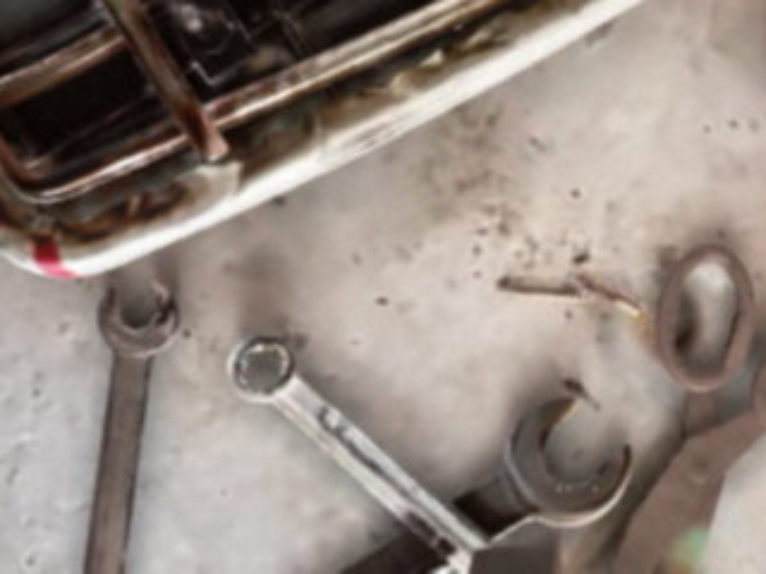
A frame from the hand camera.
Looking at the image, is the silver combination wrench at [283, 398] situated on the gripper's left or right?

left

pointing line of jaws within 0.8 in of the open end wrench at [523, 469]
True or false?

false

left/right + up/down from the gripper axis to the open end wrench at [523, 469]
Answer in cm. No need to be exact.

3 cm left and 2 cm down

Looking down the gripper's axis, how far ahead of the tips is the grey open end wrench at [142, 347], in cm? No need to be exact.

approximately 12 cm

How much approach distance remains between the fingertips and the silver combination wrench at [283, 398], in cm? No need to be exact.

approximately 11 cm

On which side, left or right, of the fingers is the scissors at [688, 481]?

right

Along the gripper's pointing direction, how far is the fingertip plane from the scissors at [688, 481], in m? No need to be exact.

approximately 0.12 m

